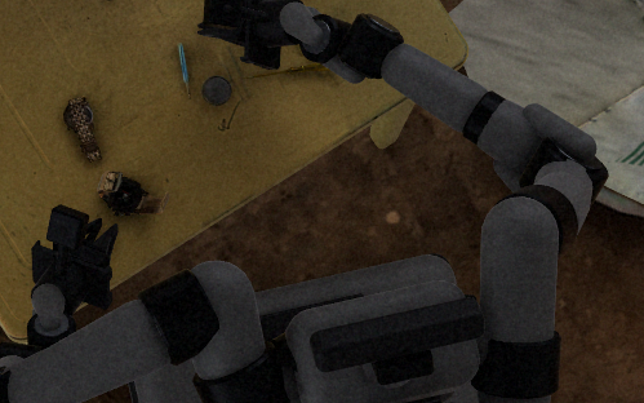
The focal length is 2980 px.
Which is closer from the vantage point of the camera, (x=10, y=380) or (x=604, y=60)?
(x=10, y=380)

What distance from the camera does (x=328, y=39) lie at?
353.9 centimetres

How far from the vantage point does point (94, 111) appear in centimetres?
369.1

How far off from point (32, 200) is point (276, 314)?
599mm

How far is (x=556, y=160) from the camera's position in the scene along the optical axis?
3411 millimetres

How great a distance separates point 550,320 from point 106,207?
69.9cm

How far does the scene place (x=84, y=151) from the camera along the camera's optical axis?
3672 mm

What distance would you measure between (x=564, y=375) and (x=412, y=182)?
360mm

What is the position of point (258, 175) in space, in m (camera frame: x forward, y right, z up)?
(3.693, -0.078, 0.033)

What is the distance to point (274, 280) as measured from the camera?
4.368 m

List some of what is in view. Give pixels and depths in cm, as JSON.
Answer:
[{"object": "brown watch", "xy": [74, 113], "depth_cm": 367.4}]

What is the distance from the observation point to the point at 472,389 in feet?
13.733

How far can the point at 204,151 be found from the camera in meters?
3.693

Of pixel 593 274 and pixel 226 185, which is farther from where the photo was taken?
pixel 593 274

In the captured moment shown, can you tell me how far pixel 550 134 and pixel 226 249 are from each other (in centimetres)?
101.3

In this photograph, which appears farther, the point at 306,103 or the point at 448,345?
the point at 306,103

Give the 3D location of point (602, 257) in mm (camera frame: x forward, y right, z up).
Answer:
(4405, 413, -83)

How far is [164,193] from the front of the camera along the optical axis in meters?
3.682
